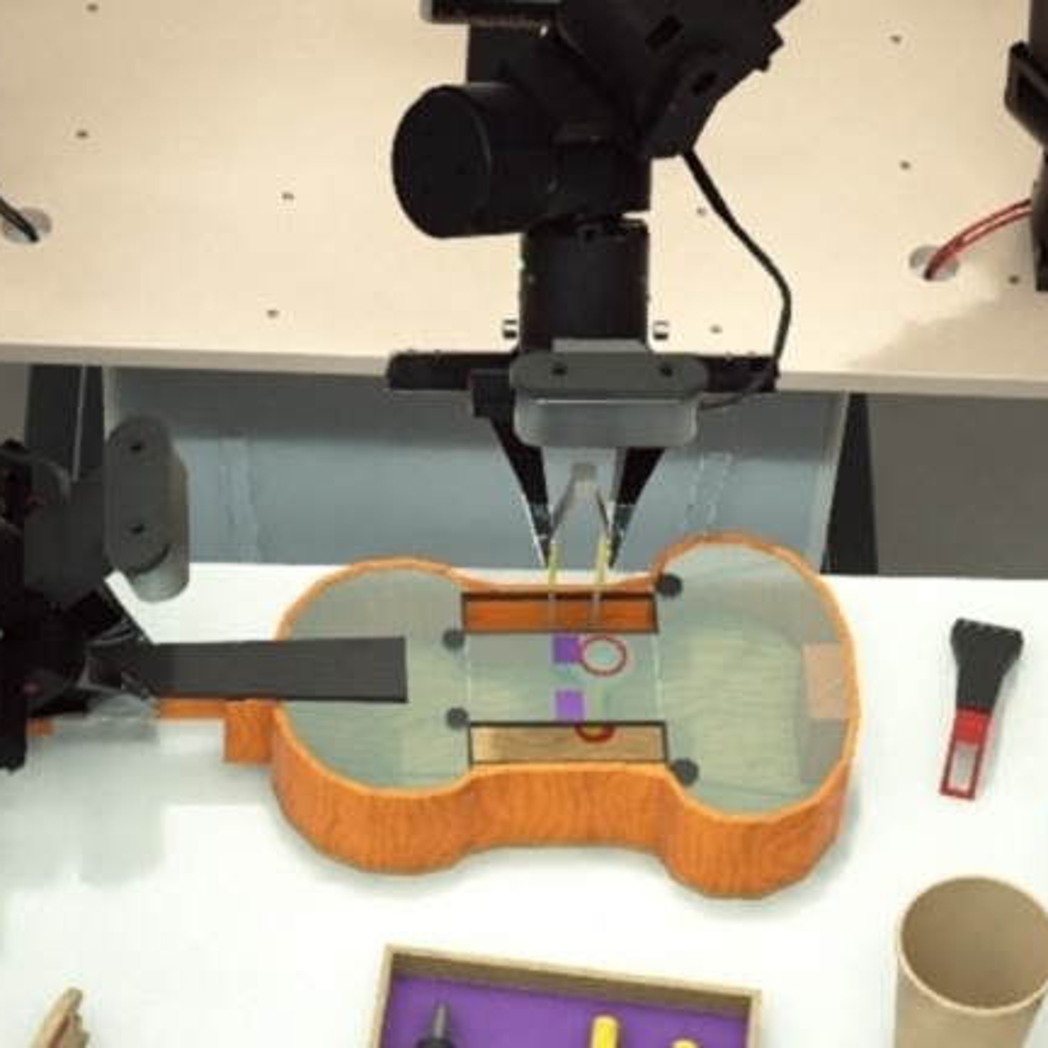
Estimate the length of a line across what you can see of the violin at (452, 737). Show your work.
True size ≈ 28.4 cm
Edges: (223, 755), (860, 707)
Size in the image = sqrt((860 - 223)^2 + (755 - 707)^2) = 639 px
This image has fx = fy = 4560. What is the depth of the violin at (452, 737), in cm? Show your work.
Distance from the camera = focal length * true size / size in the image = 4560 * 28.4 / 639 = 202.7 cm
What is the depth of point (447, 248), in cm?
228.8
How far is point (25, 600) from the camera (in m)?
1.93
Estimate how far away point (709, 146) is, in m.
2.35
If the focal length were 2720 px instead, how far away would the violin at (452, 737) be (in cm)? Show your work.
Distance from the camera = focal length * true size / size in the image = 2720 * 28.4 / 639 = 120.9 cm
